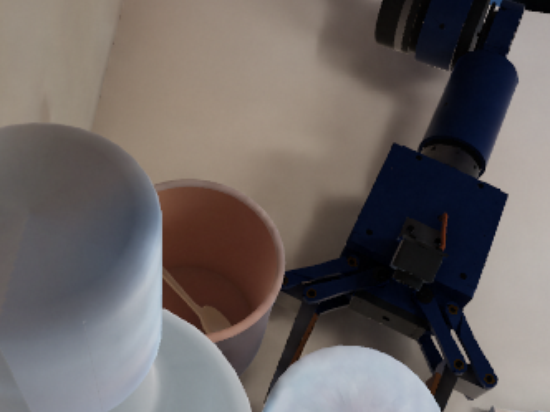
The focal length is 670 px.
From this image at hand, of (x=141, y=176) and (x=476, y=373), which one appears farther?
(x=476, y=373)

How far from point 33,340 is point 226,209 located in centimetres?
29.6

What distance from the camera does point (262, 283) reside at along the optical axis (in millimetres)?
385

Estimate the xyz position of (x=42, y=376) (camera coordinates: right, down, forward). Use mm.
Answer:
(-31, 23, 91)

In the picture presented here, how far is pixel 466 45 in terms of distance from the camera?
1.631ft

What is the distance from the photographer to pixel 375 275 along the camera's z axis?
393 millimetres

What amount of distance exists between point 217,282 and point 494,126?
215mm

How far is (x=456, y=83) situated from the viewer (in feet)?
1.544

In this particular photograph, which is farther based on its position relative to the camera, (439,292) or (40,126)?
(439,292)

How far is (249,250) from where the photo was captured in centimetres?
39.0

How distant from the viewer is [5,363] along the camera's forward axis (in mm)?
86

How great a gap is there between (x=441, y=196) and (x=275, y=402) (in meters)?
0.191

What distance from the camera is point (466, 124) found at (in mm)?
443

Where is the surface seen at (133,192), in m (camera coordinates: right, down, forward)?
(-0.019, -0.002, 0.093)

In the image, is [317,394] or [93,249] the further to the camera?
[317,394]

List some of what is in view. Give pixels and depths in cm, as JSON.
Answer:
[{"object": "spoon", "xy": [207, 313], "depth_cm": 39.8}]

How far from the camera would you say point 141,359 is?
10.8cm

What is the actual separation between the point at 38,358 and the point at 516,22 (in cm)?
47.5
